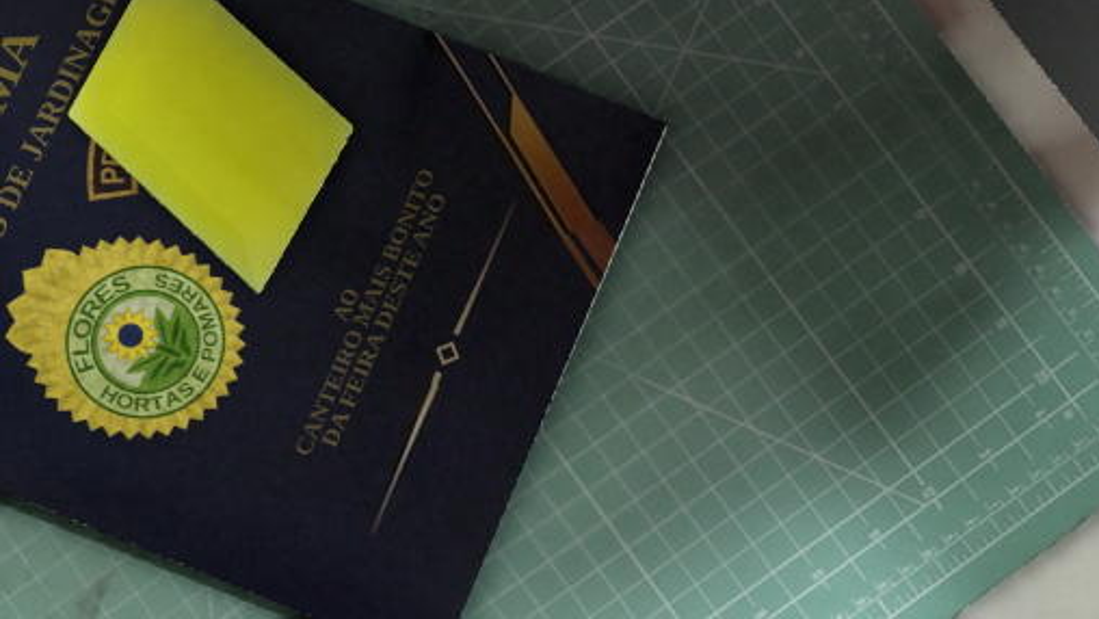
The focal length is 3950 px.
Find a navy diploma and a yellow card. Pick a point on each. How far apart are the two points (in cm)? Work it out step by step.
Navy diploma: at (373, 314), depth ≈ 146.4 cm
Yellow card: at (269, 159), depth ≈ 147.3 cm
Gap across the image ≈ 7.0 cm
Depth gap = 147.3 - 146.4 = 0.9 cm
Straight-line distance = √(gap across the image² + depth gap²) = √(7.0² + 0.9²) = 7.1 cm
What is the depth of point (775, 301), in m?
1.48
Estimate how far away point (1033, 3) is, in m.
1.99
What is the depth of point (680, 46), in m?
1.51
